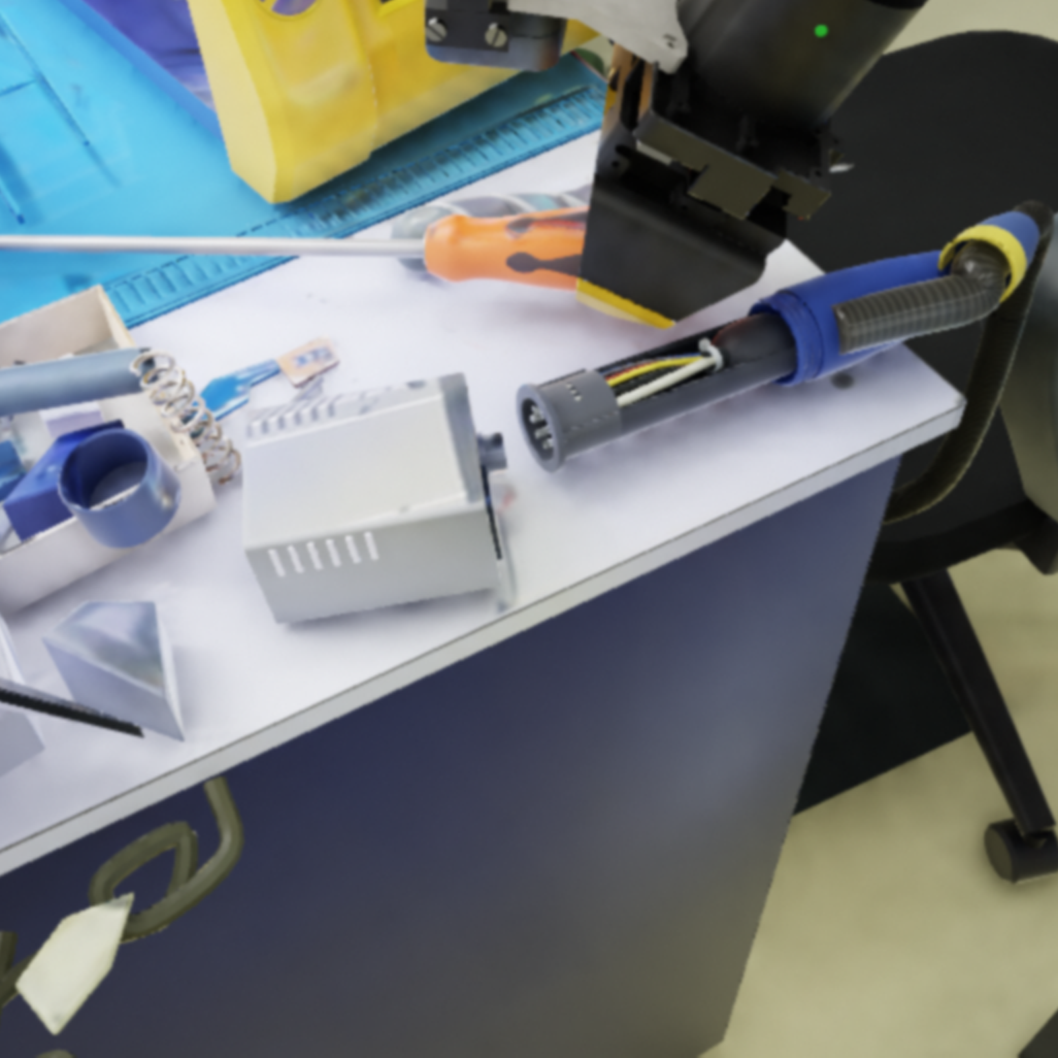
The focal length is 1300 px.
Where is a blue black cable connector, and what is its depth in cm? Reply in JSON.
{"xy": [676, 373], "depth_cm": 41.9}
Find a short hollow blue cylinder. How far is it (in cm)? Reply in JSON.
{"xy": [92, 466], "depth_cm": 40.4}
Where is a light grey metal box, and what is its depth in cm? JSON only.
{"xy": [336, 495], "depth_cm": 37.4}
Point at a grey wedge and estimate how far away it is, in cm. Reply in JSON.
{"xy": [131, 655], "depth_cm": 36.2}
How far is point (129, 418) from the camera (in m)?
0.457
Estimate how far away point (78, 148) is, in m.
0.566
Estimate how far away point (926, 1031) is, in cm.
100.0
